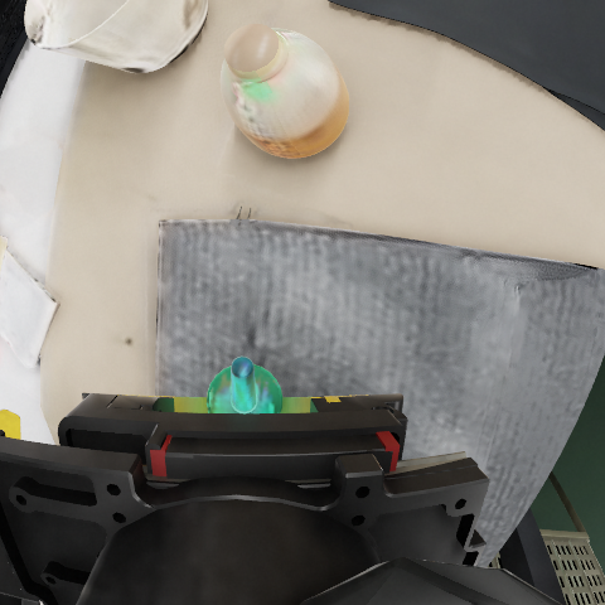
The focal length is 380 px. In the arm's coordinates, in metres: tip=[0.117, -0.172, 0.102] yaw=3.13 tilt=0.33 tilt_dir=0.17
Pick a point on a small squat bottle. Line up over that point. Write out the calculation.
Small squat bottle: at (310, 102)
Spot straight below the gripper: (291, 352)
Error right in the picture: about 0.020 m
Error up in the picture: about 0.136 m
Picture right, in the arm's axes = (cos(yaw), sin(yaw)) = (cos(3.13), sin(3.13)) = (-1.000, 0.012)
Picture up, in the arm's axes = (-sin(yaw), cos(yaw)) = (-0.012, -1.000)
Move = error right * picture right + error up * picture up = 0.020 * (-1.000, 0.012) + 0.136 * (-0.012, -1.000) = (-0.022, -0.136) m
Target = tip + move = (0.117, -0.172) + (-0.022, -0.136) = (0.095, -0.308) m
Distance to move = sqrt((-0.022)^2 + (-0.136)^2) = 0.138 m
Lined up before the move (within 0.02 m)? 0.138 >= 0.02, so no
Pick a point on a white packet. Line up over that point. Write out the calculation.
White packet: at (18, 296)
Spot straight below the gripper: (291, 352)
Error right in the picture: about -0.260 m
Error up in the picture: about 0.021 m
Picture right, in the arm's axes = (cos(yaw), sin(yaw)) = (cos(3.13), sin(3.13)) = (-1.000, 0.012)
Picture up, in the arm's axes = (-sin(yaw), cos(yaw)) = (-0.012, -1.000)
Move = error right * picture right + error up * picture up = -0.260 * (-1.000, 0.012) + 0.021 * (-0.012, -1.000) = (0.260, -0.024) m
Target = tip + move = (0.117, -0.172) + (0.260, -0.024) = (0.377, -0.196) m
Distance to move = sqrt(0.260^2 + (-0.024)^2) = 0.261 m
Lined up before the move (within 0.02 m)? 0.261 >= 0.02, so no
